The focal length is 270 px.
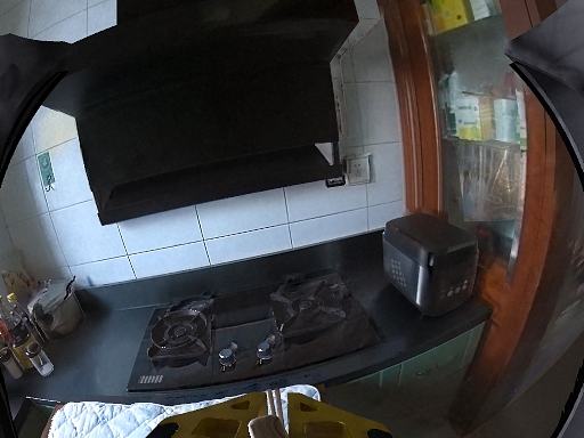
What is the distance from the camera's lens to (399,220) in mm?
874

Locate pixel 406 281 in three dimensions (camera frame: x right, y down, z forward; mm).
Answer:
(355, 193, 777)

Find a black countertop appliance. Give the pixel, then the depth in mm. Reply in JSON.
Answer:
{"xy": [443, 284], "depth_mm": 647}

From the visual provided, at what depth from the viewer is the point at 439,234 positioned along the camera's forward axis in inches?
28.41

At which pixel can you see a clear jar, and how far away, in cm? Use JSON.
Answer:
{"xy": [43, 362], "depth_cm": 56.2}

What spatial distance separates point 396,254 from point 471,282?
26.1 cm

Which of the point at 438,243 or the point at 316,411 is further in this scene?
the point at 438,243

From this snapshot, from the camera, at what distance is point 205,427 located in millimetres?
58

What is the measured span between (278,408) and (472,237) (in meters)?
0.673

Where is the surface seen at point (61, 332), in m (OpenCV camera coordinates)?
(-0.928, 0.456, 0.745)

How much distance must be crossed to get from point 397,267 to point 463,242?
0.241 m

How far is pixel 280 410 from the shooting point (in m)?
0.313

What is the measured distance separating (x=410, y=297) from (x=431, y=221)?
25.7cm

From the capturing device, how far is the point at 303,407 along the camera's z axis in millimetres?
72

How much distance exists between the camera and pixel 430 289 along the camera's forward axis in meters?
0.664

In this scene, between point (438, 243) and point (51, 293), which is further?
point (51, 293)

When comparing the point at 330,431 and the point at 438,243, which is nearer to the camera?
the point at 330,431

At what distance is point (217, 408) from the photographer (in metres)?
0.064

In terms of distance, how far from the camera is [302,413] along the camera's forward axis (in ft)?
0.211
